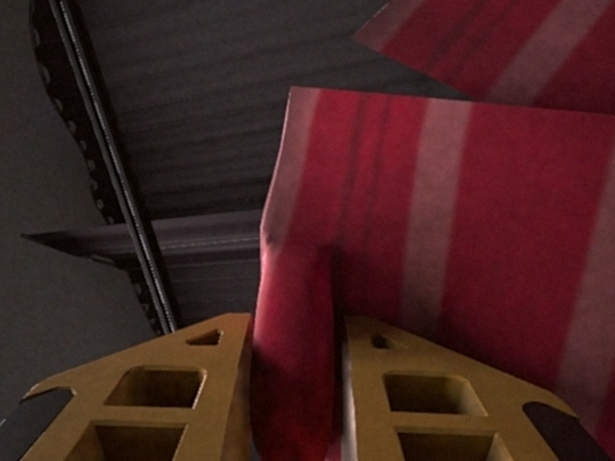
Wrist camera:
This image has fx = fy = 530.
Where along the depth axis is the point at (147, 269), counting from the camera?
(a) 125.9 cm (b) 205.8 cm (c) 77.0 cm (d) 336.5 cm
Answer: a
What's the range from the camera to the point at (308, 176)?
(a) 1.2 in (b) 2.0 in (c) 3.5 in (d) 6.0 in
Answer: c
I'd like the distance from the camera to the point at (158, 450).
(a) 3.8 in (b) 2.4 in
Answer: b
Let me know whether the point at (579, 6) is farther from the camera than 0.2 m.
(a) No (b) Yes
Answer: a
